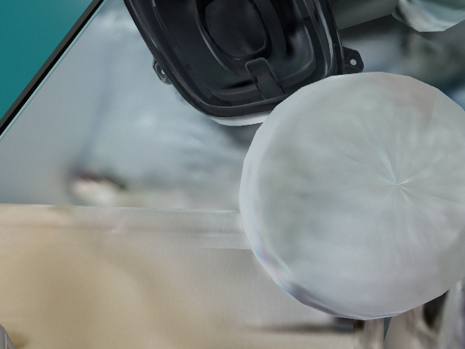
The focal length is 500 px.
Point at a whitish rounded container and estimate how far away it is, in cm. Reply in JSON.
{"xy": [378, 162], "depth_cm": 17.4}
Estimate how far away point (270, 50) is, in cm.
30.2
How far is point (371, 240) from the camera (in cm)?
17.3
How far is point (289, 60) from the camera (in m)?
0.308
